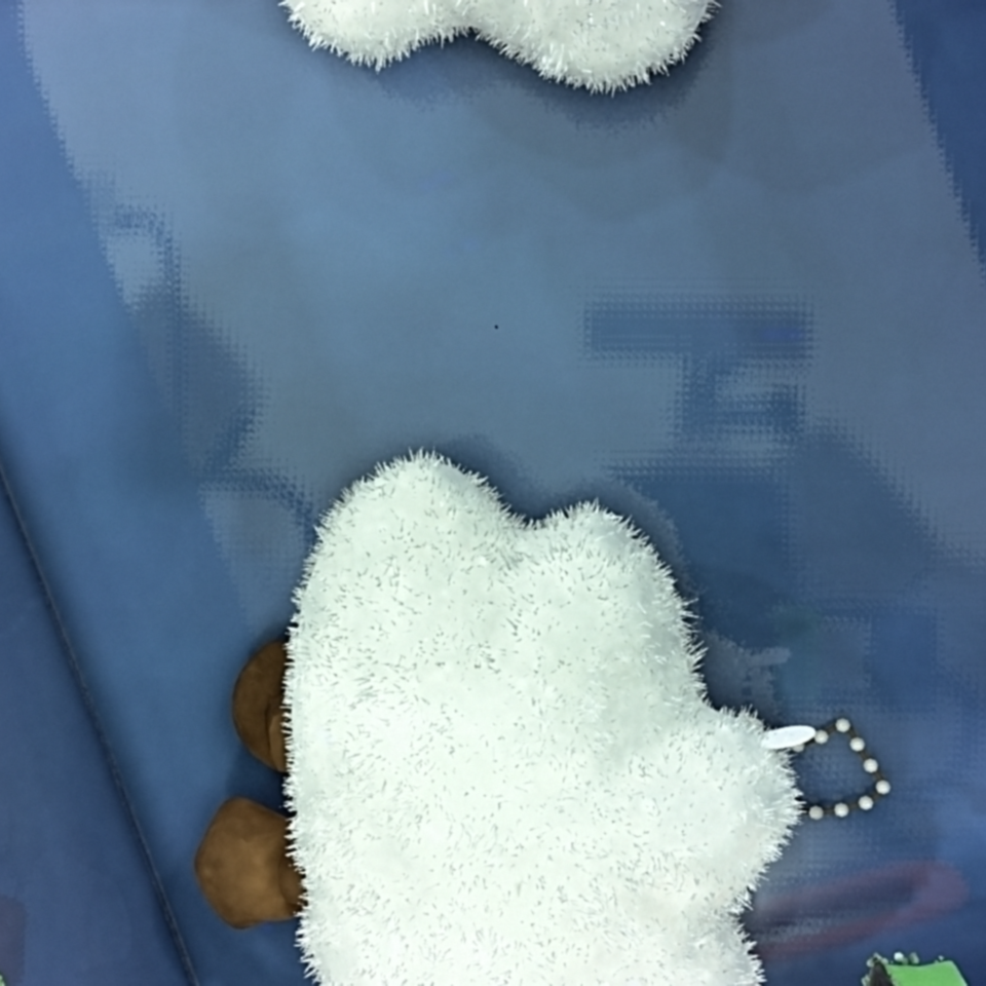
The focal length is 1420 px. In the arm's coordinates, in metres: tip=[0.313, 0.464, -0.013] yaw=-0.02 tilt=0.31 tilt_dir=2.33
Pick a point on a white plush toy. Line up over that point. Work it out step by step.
White plush toy: pixel (546, 707)
Going straight down, the gripper lands at: (485, 855)
Error right in the picture: about 0.009 m
Error up in the picture: about 0.020 m
Picture right, in the arm's axes = (cos(yaw), sin(yaw)) = (cos(-0.02), sin(-0.02)) = (1.000, -0.020)
Picture up, in the arm's axes = (-sin(yaw), cos(yaw)) = (0.020, 1.000)
Move = error right * picture right + error up * picture up = 0.009 * (1.000, -0.020) + 0.020 * (0.020, 1.000) = (0.009, 0.020) m
Goal = tip + move = (0.313, 0.464) + (0.009, 0.020) = (0.322, 0.484) m
Length of the move = sqrt(0.009^2 + 0.020^2) = 0.022 m
Lined up already (within 0.02 m)? 0.022 >= 0.02, so no
